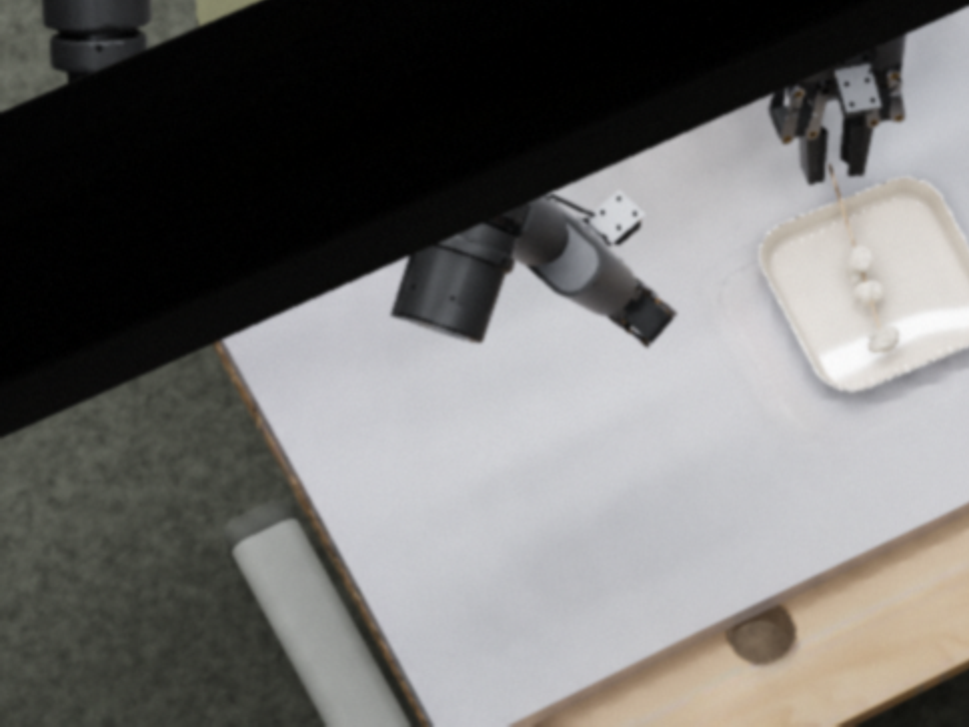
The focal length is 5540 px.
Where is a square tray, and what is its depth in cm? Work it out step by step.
Pixel: (915, 253)
Opposite edges: (788, 320), (968, 246)
Size in pixels = √((968 - 788)² + (320 - 246)²) = 195 px
Real size ≈ 14.8 cm
Depth = focal length · real size / size in pixels = 5540 · 14.8 / 195 = 420.5 cm
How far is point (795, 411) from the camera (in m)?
4.111
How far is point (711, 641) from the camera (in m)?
4.044
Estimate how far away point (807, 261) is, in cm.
416.8
